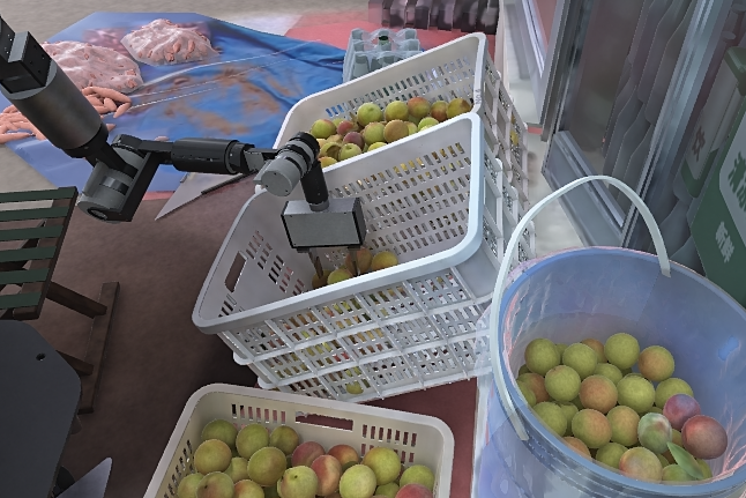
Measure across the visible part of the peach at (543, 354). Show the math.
True size ≈ 4.7 cm
Opposite edges: (529, 369), (554, 344)
Size in the image = √((554 − 529)² + (369 − 344)²) = 35 px
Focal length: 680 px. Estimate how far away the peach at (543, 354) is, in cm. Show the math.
Distance = focal length × true size / size in the image = 680 × 4.7 / 35 = 91.3 cm
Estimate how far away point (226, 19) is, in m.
2.495
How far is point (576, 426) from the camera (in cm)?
82.7
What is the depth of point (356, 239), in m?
1.265
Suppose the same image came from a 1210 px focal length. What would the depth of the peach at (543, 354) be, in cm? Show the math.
Distance = focal length × true size / size in the image = 1210 × 4.7 / 35 = 162.5 cm
